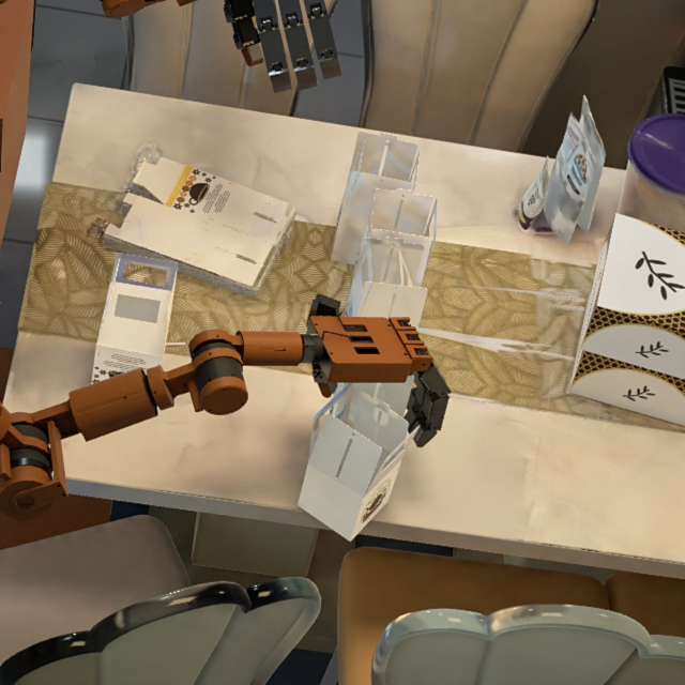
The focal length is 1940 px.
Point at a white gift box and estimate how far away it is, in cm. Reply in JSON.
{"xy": [130, 304], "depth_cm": 300.6}
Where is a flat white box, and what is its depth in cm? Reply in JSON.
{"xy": [197, 226], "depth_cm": 323.5}
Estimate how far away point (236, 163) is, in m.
3.41
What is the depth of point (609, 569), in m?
3.58
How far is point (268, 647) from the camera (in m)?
2.69
